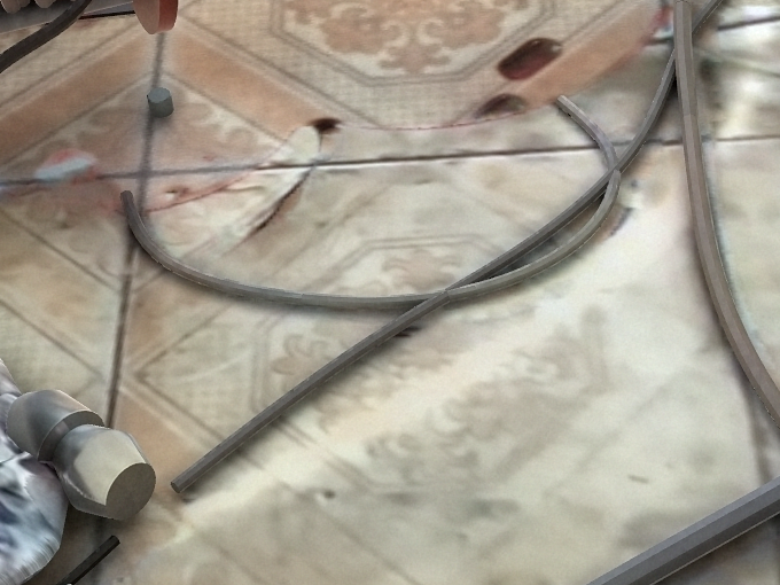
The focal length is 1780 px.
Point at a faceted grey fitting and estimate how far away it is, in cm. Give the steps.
Position in the image: (62, 437)
Opposite edges: (29, 392), (139, 510)
Span in pixels = sqrt((139 - 29)**2 + (510 - 392)**2) = 161 px
Physical span ~ 7.7 cm
Depth = focal length * physical span / span in pixels = 1780 * 7.7 / 161 = 85.1 cm
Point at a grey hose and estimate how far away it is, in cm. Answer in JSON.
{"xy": [750, 516], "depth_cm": 77.2}
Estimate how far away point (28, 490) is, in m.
0.787
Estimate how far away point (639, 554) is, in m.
0.760
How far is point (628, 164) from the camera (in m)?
0.955
